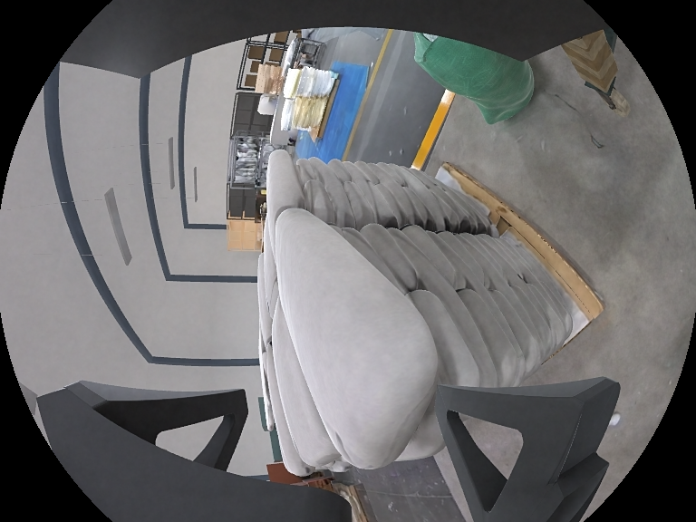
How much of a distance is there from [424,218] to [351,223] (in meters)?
0.236

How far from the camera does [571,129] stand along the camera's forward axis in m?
0.524

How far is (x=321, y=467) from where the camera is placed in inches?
20.56

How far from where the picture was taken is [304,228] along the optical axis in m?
0.297

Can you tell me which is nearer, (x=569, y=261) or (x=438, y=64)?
(x=438, y=64)

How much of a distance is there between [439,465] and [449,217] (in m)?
1.470

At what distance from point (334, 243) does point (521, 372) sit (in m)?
0.391

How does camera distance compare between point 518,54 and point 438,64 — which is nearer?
point 518,54

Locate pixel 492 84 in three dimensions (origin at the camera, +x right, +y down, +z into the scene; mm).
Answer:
(448, -546, 515)

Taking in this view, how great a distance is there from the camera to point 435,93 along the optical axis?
1.207 meters

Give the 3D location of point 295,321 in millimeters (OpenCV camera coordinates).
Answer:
(-57, 66, 256)

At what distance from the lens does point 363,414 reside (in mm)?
147

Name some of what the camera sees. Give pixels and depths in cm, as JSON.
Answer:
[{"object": "wooden pallet", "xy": [579, 312], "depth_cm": 49.2}, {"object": "cushion", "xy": [383, 343], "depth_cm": 14.3}]

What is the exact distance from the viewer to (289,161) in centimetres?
62.0

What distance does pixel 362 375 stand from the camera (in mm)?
143

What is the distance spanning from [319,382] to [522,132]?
44.83 inches

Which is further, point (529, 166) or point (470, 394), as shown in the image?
point (529, 166)

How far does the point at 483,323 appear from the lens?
0.354 metres
